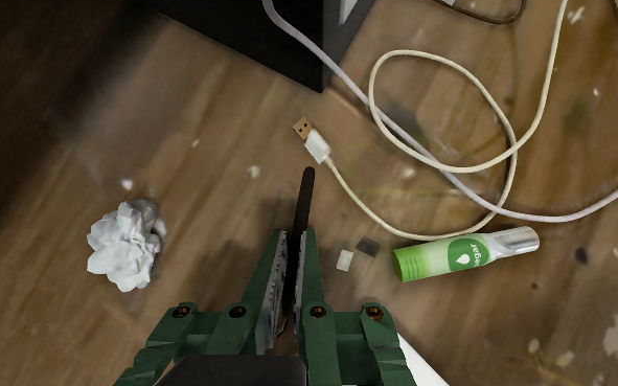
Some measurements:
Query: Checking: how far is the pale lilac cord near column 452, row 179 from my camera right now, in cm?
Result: Approximately 17.7 cm.
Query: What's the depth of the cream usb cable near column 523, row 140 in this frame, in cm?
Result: Approximately 16.7 cm.
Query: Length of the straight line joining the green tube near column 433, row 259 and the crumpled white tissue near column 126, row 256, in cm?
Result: Approximately 17.6 cm.
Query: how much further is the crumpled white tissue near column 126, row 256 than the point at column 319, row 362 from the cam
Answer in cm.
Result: Approximately 8.7 cm.
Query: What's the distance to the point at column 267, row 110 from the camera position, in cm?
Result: Approximately 20.5 cm.
